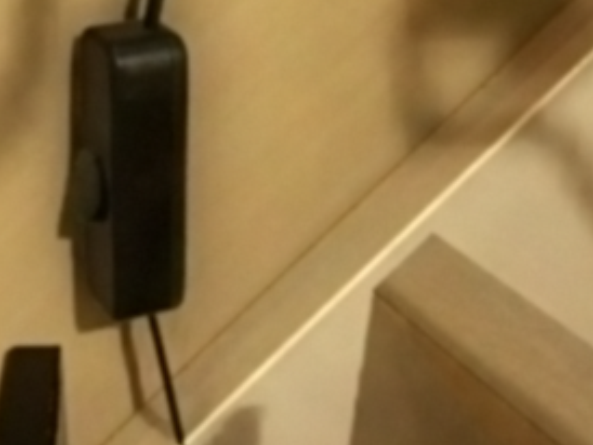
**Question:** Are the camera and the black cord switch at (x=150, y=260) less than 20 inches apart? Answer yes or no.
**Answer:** yes

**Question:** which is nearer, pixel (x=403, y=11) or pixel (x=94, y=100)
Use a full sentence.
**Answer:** Comparing how far pixel (x=403, y=11) and pixel (x=94, y=100) are from the camera, the nearer is pixel (x=94, y=100).

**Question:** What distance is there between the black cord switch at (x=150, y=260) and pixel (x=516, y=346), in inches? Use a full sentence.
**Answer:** The direct distance between the black cord switch at (x=150, y=260) and pixel (x=516, y=346) works out to 2.9 inches.

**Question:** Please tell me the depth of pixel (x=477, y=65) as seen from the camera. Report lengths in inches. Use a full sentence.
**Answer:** The distance between the camera and pixel (x=477, y=65) comes out to 11.5 inches.

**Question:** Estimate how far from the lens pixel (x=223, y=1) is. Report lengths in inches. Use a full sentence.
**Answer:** In camera coordinates, pixel (x=223, y=1) has a depth of 9.9 inches.

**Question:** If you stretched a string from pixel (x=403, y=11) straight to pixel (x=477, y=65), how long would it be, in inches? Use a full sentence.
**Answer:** The estimated distance from pixel (x=477, y=65) to pixel (x=403, y=11) is 1.1 inches.

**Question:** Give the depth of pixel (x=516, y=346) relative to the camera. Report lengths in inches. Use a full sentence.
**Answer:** The picture puts pixel (x=516, y=346) at a depth of 10.0 inches.

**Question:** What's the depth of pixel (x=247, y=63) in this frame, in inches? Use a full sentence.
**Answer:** The depth at pixel (x=247, y=63) is 10.3 inches.

